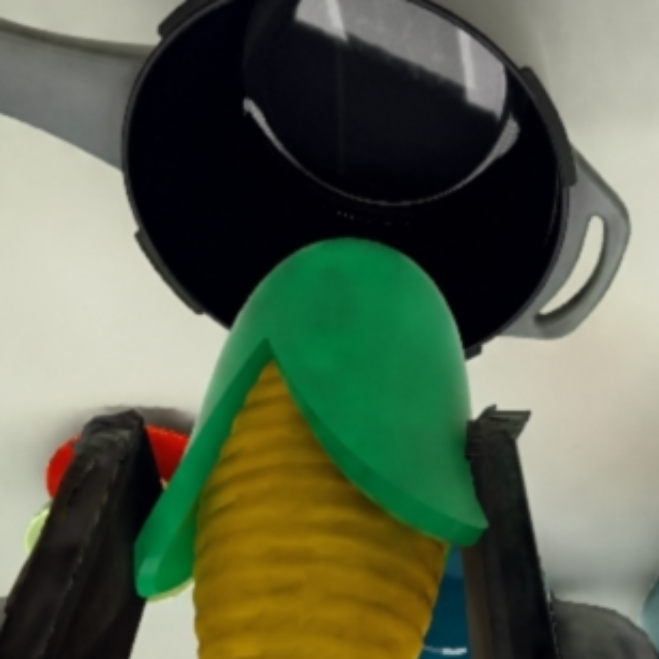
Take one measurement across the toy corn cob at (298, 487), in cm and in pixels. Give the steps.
Actual span: about 4.0 cm
Edges: (191, 434), (446, 561)
Span in the image = sqrt((446 - 191)^2 + (561 - 434)^2) = 285 px
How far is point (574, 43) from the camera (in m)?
0.251
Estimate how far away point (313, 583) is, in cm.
9.1
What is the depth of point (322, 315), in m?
0.110
